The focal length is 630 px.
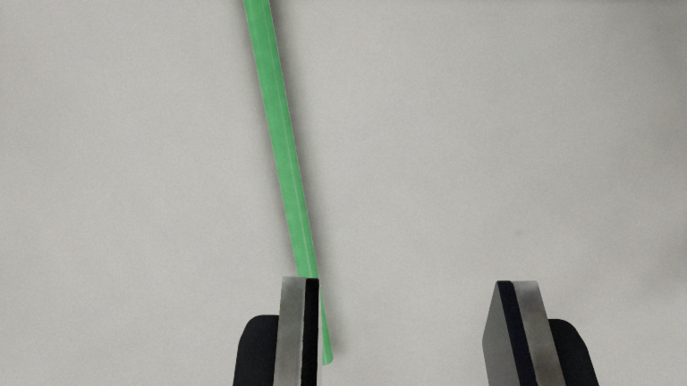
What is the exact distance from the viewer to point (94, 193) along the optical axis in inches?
8.95

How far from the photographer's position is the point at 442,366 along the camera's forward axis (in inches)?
10.30

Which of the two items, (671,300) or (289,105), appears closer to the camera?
(289,105)

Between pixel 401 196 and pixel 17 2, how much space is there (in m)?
0.141

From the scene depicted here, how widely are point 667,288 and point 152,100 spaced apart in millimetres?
205

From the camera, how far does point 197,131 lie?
0.217 metres

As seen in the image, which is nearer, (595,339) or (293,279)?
(293,279)

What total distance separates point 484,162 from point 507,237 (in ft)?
0.107

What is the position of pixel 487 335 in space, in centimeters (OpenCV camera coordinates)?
(2.8, 2.8, 12.3)

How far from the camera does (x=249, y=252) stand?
238mm

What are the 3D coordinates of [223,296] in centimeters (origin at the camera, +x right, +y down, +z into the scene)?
(-4.7, 4.1, 24.7)

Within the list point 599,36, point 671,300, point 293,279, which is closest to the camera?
point 293,279

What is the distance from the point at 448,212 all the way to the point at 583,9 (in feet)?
0.268

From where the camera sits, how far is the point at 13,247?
0.237 meters

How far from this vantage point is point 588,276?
243 millimetres

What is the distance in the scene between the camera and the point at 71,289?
245 millimetres

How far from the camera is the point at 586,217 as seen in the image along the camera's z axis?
23.2 cm
